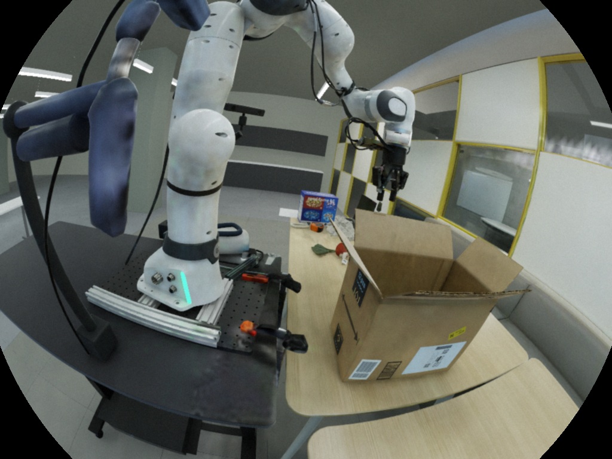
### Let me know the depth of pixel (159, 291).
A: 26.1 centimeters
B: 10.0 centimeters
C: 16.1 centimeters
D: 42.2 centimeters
D

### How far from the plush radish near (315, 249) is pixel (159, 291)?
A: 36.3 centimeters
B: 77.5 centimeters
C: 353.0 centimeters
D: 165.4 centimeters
B

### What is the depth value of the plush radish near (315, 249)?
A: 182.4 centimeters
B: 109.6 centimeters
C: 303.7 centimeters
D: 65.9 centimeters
B

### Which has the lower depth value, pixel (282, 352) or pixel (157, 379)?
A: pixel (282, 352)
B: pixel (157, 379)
B

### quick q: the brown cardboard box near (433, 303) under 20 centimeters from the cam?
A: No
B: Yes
A

